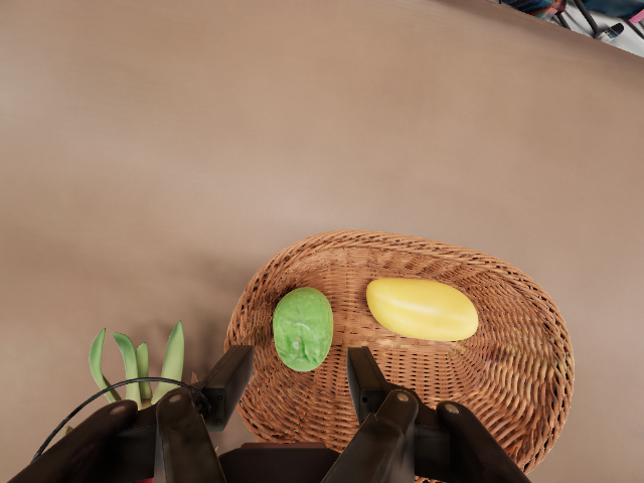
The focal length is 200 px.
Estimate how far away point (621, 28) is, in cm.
30.6
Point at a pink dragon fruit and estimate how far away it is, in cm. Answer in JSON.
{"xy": [134, 365], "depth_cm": 18.7}
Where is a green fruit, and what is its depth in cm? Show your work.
Position in the image: (297, 330)
Opposite edges: (272, 329), (333, 329)
Size in pixels = 333 − 272 = 61 px
Real size ≈ 5.9 cm
Distance = focal length × real size / size in pixels = 200 × 5.9 / 61 = 19.3 cm
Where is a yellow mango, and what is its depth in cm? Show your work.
Position in the image: (447, 310)
Opposite edges: (368, 304), (477, 314)
Size in pixels = √((477 − 368)² + (314 − 304)²) = 109 px
Real size ≈ 11.2 cm
Distance = focal length × real size / size in pixels = 200 × 11.2 / 109 = 20.6 cm
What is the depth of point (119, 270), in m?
0.266
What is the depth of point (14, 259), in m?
0.264
